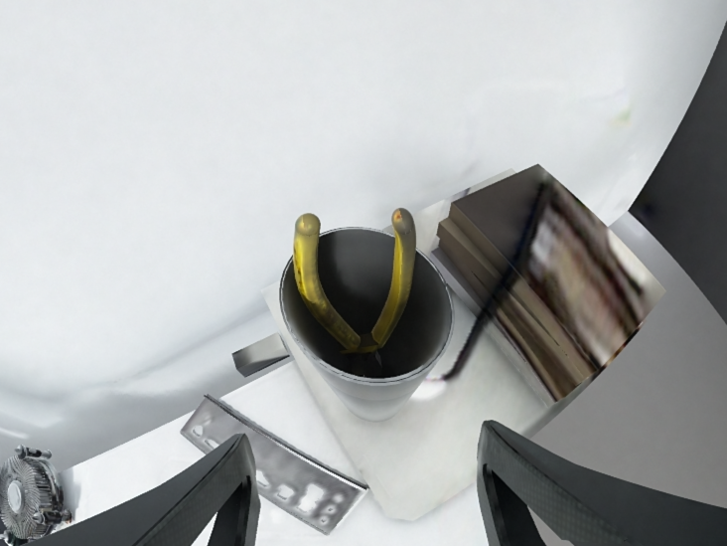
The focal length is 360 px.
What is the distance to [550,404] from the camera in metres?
0.259

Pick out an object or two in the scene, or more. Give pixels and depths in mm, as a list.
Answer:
- silver cpu cooler (19, 470): 205 mm
- yellow handled pliers (303, 233): 143 mm
- metal port shield plate (276, 465): 267 mm

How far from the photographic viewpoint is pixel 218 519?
7.1 centimetres

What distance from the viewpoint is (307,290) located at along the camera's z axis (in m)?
0.165

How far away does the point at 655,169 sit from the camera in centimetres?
114.7

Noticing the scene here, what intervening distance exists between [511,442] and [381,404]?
0.109 metres

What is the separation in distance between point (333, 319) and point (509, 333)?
16.8cm

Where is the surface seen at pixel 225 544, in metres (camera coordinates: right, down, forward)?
(-0.034, 0.067, 0.065)

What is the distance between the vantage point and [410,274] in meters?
0.163

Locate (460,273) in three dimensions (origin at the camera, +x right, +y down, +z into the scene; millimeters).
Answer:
(89, 1, 320)

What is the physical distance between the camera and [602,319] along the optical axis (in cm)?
22.5

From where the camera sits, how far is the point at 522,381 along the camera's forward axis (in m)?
0.280

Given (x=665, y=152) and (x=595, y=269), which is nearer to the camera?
(x=595, y=269)

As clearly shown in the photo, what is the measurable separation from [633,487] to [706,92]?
1.592 metres

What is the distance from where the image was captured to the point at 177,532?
4.3 cm

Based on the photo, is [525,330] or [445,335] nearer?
[445,335]

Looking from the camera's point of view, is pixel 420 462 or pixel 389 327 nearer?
pixel 389 327
